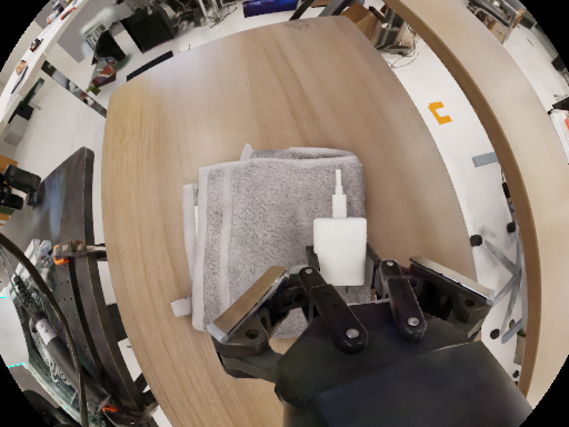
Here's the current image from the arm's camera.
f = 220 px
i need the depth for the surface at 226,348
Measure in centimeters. 7
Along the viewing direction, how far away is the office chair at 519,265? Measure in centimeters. 66
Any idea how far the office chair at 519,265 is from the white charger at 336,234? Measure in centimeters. 137
